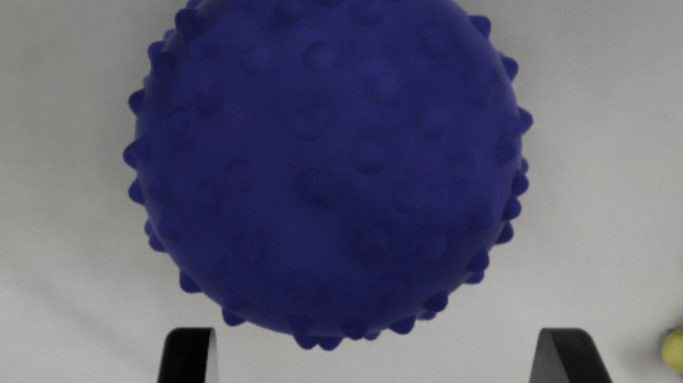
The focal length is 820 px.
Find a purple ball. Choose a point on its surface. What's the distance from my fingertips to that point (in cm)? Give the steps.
Where the fingertips would meet: pixel (373, 357), depth: about 12.6 cm
Purple ball: pixel (304, 190), depth: about 13.6 cm
Forward = object depth - fingertip depth = 13.6 - 12.6 = 1.0 cm
Right of the fingertips: about -1.1 cm
Down from the fingertips: about -2.5 cm
Distance = sqrt(forward^2 + right^2 + down^2) = sqrt(1.0^2 + (-1.1)^2 + (-2.5)^2) = 2.9 cm
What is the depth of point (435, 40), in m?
0.144
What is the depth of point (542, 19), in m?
0.209
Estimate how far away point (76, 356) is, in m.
0.269
